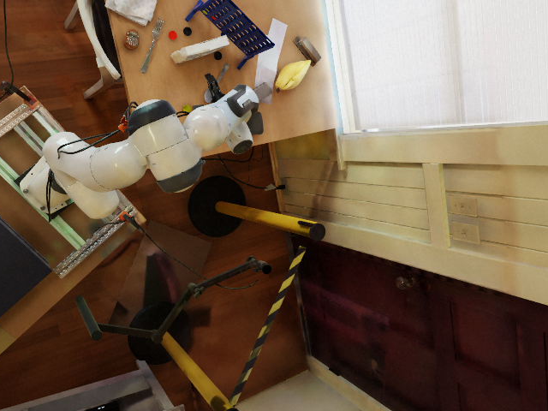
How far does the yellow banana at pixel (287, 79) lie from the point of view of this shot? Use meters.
approx. 1.88 m
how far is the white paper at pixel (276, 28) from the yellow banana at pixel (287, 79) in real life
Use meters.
approx. 0.22 m
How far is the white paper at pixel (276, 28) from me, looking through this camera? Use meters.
approx. 1.90 m
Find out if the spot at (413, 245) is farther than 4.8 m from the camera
no
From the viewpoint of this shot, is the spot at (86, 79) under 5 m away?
yes
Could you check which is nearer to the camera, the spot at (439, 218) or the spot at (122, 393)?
the spot at (439, 218)
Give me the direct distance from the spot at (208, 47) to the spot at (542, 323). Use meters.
approx. 1.44 m
